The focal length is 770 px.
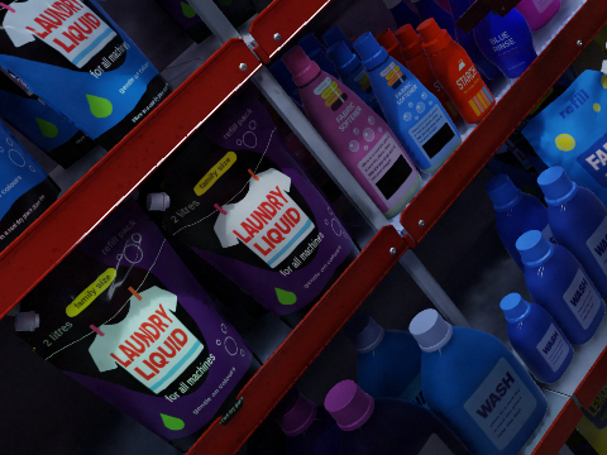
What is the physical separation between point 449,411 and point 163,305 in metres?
0.398

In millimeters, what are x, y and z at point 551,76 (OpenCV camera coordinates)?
(377, -229, 1148)

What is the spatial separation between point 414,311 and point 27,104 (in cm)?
79.2

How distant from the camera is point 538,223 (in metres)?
1.184

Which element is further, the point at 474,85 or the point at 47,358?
the point at 474,85

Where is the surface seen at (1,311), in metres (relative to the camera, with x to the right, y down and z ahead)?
(-0.307, 0.086, 0.793)

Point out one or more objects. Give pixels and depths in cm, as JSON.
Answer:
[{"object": "blue bottle", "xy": [605, 249], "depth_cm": 112.3}, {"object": "purple pouch", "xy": [159, 341], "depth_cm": 88.5}, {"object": "blue jug", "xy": [484, 384], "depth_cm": 100.4}]

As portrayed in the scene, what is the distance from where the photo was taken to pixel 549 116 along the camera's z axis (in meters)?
1.150

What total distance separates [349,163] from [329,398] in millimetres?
309

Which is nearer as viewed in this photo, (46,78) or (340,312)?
(46,78)

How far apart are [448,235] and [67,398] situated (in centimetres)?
74.8

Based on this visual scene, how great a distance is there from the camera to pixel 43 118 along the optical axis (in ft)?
3.270

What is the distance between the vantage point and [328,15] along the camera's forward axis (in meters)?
1.313

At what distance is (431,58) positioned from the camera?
109.5 cm

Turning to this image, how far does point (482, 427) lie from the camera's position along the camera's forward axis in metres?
1.012

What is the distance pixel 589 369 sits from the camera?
1.078 m

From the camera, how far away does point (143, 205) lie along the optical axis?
1028mm

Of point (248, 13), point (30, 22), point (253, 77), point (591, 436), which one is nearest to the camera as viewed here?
point (30, 22)
